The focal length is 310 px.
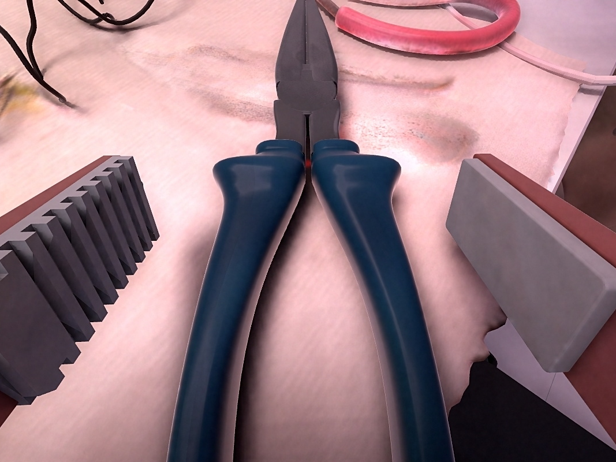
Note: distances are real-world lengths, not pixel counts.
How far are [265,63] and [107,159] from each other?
0.287 ft

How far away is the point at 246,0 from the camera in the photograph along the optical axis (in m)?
0.151

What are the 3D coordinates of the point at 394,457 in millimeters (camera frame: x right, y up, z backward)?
(18, -47, -64)

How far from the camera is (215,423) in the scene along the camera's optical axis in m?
0.060

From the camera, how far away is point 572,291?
0.039 m

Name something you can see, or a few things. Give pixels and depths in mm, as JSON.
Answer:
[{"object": "red handled scissors", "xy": [512, 8], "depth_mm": 131}, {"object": "blue handled pliers", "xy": [241, 254], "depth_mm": 74}]

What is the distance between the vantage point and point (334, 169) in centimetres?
8.1

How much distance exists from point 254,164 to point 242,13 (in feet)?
0.350

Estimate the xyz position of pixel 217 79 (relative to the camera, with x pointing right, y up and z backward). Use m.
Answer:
(-0.035, 0.060, -0.127)

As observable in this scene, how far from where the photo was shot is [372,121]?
0.380 feet

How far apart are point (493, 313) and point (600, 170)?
1.699 feet

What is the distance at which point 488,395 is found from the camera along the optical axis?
47.5 cm

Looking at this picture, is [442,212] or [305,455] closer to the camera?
[305,455]

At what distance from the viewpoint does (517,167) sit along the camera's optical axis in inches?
4.14

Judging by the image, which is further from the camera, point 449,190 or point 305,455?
point 449,190

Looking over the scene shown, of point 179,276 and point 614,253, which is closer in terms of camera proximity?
point 614,253

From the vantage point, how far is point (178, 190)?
10.4cm

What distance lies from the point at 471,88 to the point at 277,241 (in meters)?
0.103
